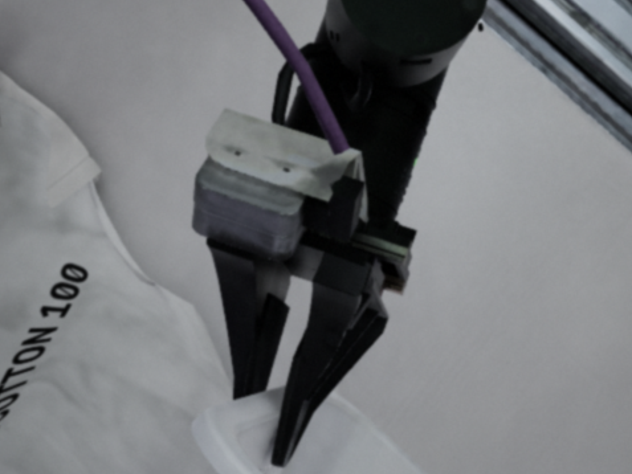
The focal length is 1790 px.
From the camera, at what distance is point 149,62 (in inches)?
46.94

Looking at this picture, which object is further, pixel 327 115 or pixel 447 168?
pixel 447 168

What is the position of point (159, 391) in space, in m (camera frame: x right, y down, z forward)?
(-0.096, 0.095, 1.101)

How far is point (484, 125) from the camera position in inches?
46.98

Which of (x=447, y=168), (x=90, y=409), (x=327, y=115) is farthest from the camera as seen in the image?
(x=447, y=168)

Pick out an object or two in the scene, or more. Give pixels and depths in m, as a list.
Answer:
- white shirt (78,167): 1.154 m

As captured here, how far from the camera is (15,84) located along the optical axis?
1.172 meters

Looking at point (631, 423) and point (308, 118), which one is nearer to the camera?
point (308, 118)

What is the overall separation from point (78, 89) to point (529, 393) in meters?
0.356

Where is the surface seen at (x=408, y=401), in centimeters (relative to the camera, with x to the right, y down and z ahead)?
(5.9, 10.6, 114.8)

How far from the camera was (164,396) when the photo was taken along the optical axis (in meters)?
1.100

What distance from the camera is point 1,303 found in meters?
1.129

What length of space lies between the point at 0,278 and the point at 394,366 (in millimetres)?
256

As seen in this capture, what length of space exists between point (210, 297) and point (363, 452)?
0.304 metres

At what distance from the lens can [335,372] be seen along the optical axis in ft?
2.558

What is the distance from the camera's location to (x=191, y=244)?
3.823 feet

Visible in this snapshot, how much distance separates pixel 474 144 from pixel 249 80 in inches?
6.13

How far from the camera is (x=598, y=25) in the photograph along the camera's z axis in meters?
1.211
